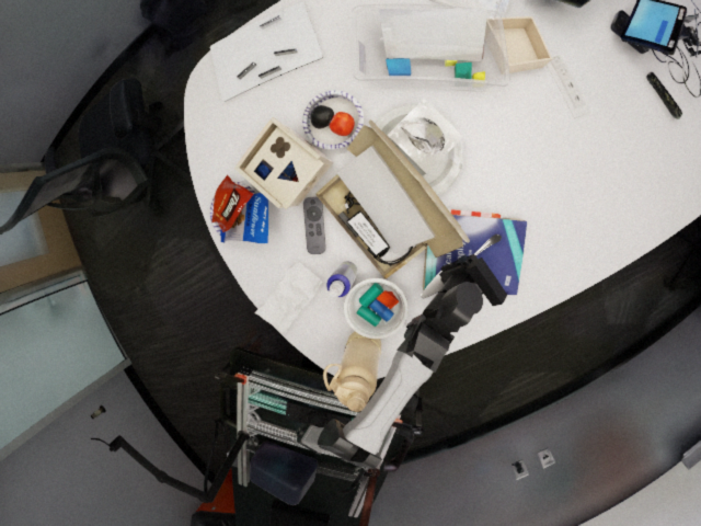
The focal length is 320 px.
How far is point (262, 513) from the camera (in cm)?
110.6
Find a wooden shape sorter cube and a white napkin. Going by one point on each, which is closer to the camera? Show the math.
Wooden shape sorter cube: pixel (294, 148), depth ≈ 62.1 cm
White napkin: pixel (303, 289), depth ≈ 81.8 cm
Depths: 62.1 < 81.8
Closer to the camera: wooden shape sorter cube
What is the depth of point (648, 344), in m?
1.354
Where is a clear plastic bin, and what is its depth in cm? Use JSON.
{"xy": [366, 61], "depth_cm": 62.1}
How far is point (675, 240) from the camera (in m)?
1.263
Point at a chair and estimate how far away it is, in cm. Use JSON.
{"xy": [116, 124], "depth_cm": 89.4}
